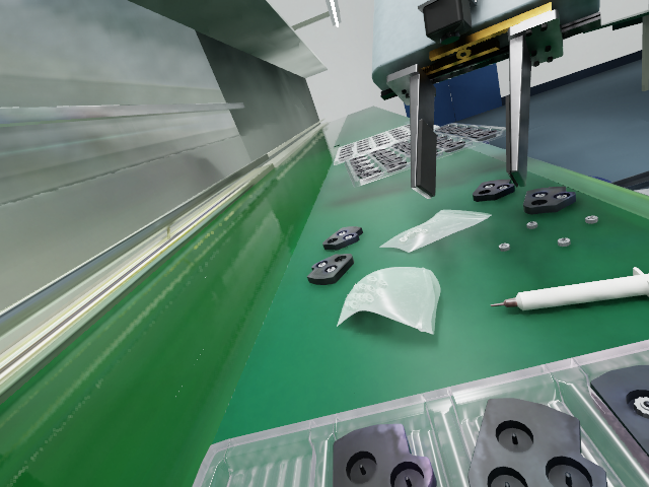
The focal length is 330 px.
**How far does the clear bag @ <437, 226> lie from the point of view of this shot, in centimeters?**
Looks like 32.3cm.

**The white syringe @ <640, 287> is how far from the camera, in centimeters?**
About 17.0cm.

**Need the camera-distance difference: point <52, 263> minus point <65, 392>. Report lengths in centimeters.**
Point <52, 263> is 20.2cm farther back.

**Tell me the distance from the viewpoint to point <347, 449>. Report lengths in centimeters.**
Somewhere near 14.7cm.

